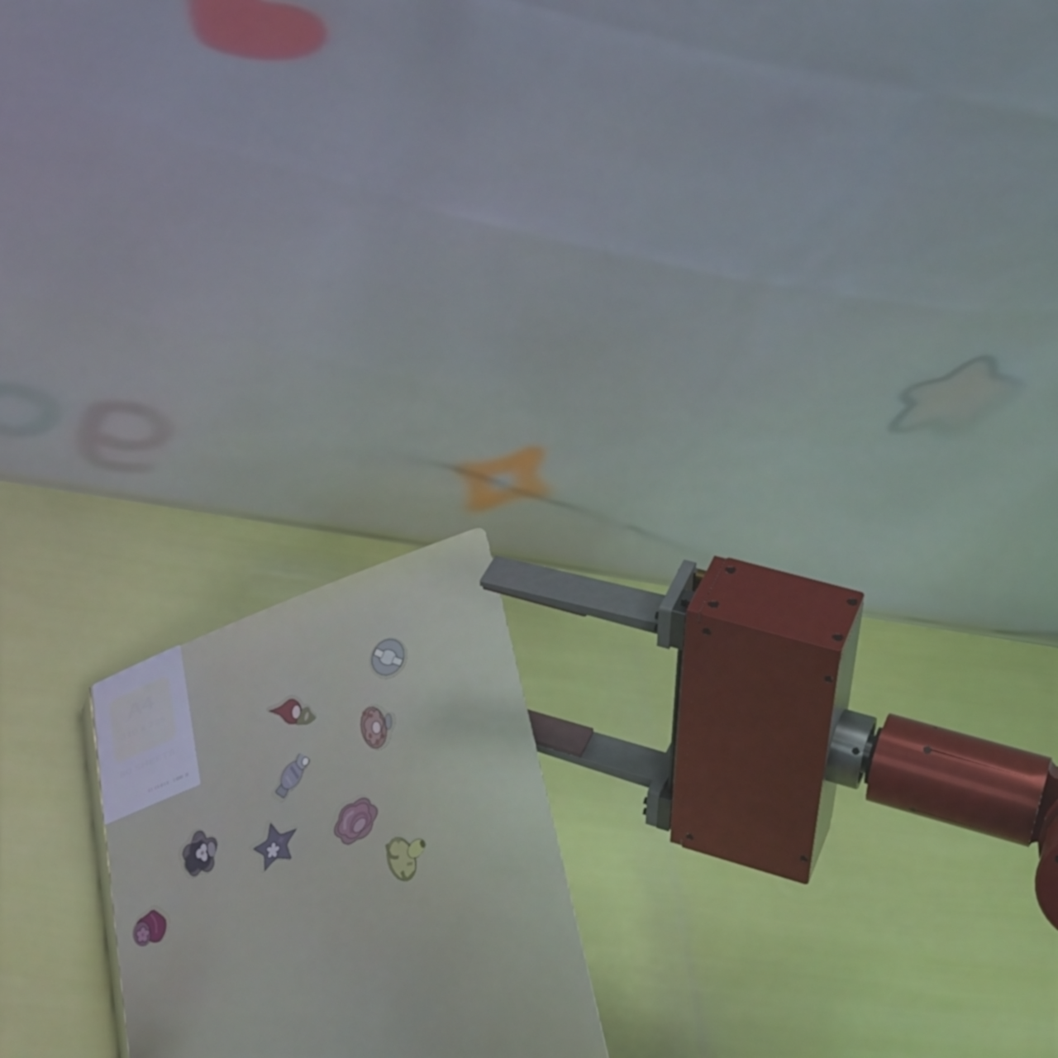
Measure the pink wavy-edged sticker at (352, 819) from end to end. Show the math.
Actual size: about 2.7 cm
Endpoints: (334, 838), (372, 800)
Size in pixels = sqrt((372 - 334)^2 + (838 - 800)^2) = 54 px
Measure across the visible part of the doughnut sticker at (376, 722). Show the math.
Actual size: about 2.2 cm
Endpoints: (368, 746), (382, 707)
Size in pixels = sqrt((382 - 368)^2 + (746 - 707)^2) = 41 px
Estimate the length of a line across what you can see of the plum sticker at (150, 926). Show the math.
Actual size: about 2.3 cm
Endpoints: (133, 940), (168, 914)
Size in pixels = sqrt((168 - 133)^2 + (940 - 914)^2) = 44 px
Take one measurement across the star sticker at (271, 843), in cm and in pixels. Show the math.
Actual size: about 2.4 cm
Endpoints: (266, 869), (275, 825)
Size in pixels = sqrt((275 - 266)^2 + (869 - 825)^2) = 45 px
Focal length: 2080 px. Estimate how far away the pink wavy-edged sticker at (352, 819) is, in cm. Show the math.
Distance from the camera = focal length * actual size / size in pixels = 2080 * 2.7 / 54 = 104.0 cm
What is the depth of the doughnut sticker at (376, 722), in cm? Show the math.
Distance from the camera = focal length * actual size / size in pixels = 2080 * 2.2 / 41 = 111.6 cm
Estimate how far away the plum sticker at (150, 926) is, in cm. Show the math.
Distance from the camera = focal length * actual size / size in pixels = 2080 * 2.3 / 44 = 108.7 cm
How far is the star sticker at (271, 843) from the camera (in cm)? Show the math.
Distance from the camera = focal length * actual size / size in pixels = 2080 * 2.4 / 45 = 110.9 cm
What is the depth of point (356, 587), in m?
1.15
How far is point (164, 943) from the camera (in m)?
1.09
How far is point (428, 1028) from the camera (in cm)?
100.2
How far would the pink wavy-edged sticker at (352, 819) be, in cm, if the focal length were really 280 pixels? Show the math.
Distance from the camera = focal length * actual size / size in pixels = 280 * 2.7 / 54 = 14.0 cm
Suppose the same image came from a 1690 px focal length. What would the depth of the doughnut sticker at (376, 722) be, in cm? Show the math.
Distance from the camera = focal length * actual size / size in pixels = 1690 * 2.2 / 41 = 90.7 cm
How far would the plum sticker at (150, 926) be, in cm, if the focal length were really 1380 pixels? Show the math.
Distance from the camera = focal length * actual size / size in pixels = 1380 * 2.3 / 44 = 72.1 cm
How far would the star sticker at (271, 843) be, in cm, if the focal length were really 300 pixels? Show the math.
Distance from the camera = focal length * actual size / size in pixels = 300 * 2.4 / 45 = 16.0 cm
